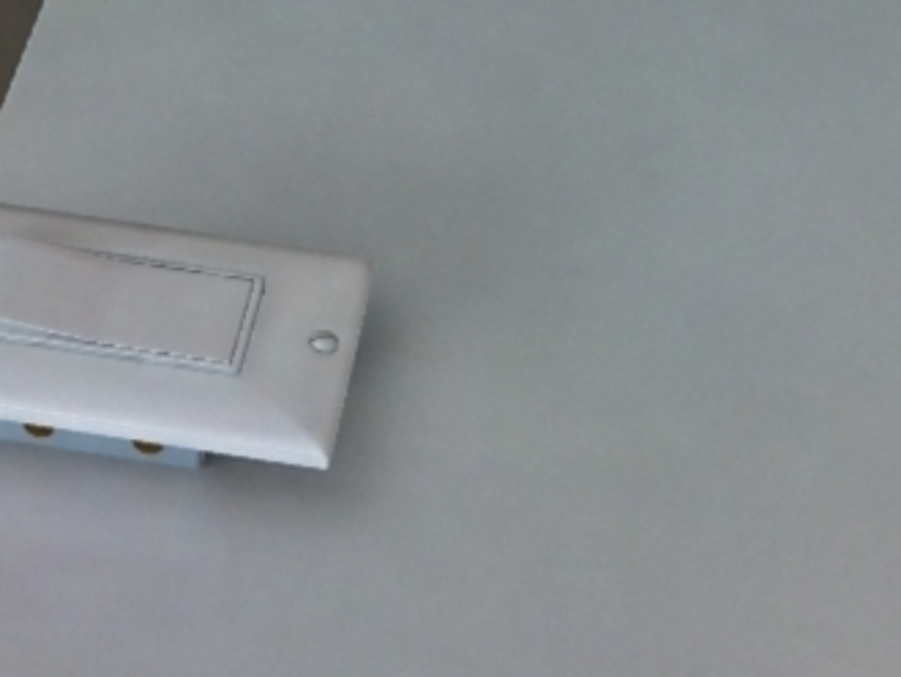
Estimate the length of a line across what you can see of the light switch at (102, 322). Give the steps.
True size ≈ 5.8 cm
Endpoints: (83, 452), (117, 221)
Size in pixels = √((117 − 83)² + (452 − 221)²) = 233 px
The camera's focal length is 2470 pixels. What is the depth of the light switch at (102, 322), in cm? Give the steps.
Distance from the camera = focal length × true size ÷ size in pixels = 2470 × 5.8 ÷ 233 = 61.5 cm
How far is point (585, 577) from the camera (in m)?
0.57
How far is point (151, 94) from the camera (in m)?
0.69
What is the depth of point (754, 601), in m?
0.56
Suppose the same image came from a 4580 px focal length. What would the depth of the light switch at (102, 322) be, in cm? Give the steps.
Distance from the camera = focal length × true size ÷ size in pixels = 4580 × 5.8 ÷ 233 = 114.0 cm
